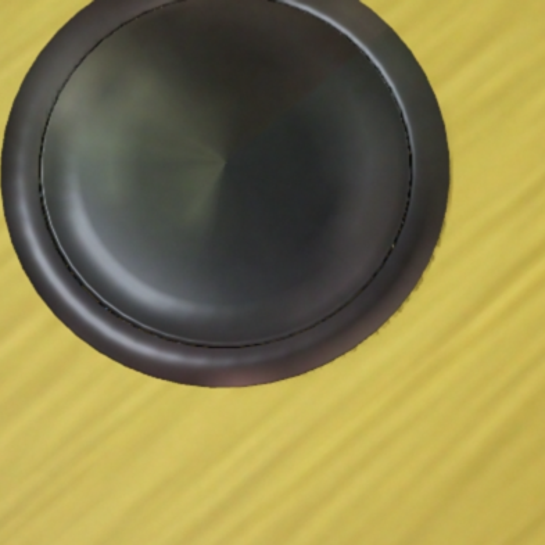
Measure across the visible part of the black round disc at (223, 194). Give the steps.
Actual size ≈ 6.0 cm
Edge pixels: (1, 194), (447, 194)
Size in the image = 447 − 1 = 446 px
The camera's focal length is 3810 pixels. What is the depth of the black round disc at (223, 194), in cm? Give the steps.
Depth = focal length × actual size / size in the image = 3810 × 6.0 / 446 = 51.3 cm
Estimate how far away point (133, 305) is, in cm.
50.7
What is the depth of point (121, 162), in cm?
51.1
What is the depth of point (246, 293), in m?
0.507
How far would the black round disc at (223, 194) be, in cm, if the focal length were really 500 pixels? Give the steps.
Depth = focal length × actual size / size in the image = 500 × 6.0 / 446 = 6.7 cm
